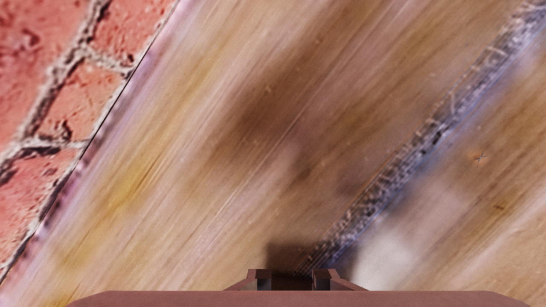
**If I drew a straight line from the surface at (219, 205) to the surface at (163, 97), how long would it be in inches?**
roughly 5.1 in

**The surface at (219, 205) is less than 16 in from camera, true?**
yes

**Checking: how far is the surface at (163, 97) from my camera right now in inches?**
roughly 11.6 in

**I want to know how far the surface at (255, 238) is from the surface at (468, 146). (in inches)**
roughly 7.8 in

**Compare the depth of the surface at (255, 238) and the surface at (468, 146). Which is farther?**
the surface at (255, 238)

